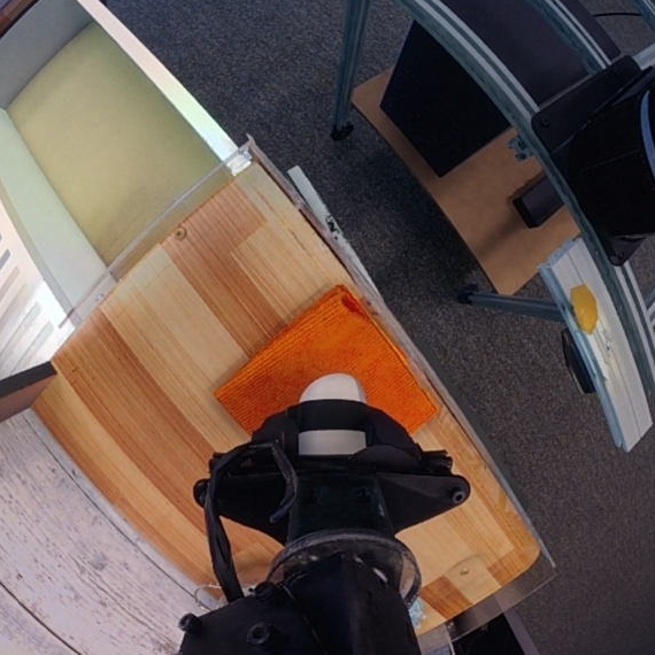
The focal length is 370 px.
From this vantage point, how far off is the spot at pixel (116, 86), in centimeters? A rough figure will do. Format: JSON
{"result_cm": 27}
How far is the spot at pixel (542, 206) from me, looking through this camera, in centimeters? A rough figure will do. Format: JSON
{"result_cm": 52}
Measure the spot at pixel (280, 54) to the spot at pixel (599, 255), straight line. Report lengths in centimeters. A rough figure will do. Format: JSON
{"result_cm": 76}
What's the 3D distance the spot at pixel (600, 420) to the spot at pixel (116, 86), in centimeters? A rough figure will do. Format: JSON
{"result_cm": 120}
Estimate depth: the spot at pixel (599, 255). Report lengths in centimeters. A rough figure will do. Format: JSON
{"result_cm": 24}
how far is it the spot at pixel (302, 582) to the spot at pixel (646, 146)
Report lengths in centimeters. A rough figure will do. Format: JSON
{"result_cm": 23}
quick q: the spot at pixel (646, 146) farther from cam than the spot at pixel (280, 54)? Format: JSON
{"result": false}
From the camera's viewpoint, is the spot at pixel (302, 582) closer in than the spot at pixel (600, 420)? Format: JSON
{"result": true}
